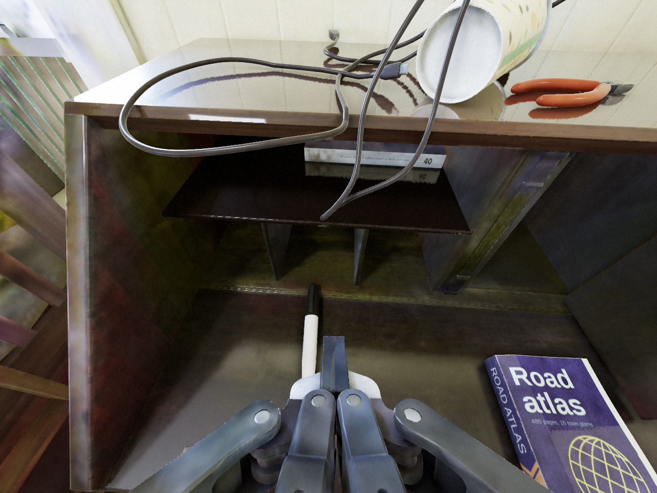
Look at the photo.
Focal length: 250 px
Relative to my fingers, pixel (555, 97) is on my right.
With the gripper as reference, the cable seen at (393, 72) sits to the right.
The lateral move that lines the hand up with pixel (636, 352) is thirty-four centimetres to the right.
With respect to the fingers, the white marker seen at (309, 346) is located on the left.
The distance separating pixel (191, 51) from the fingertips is thirty-nine centimetres.
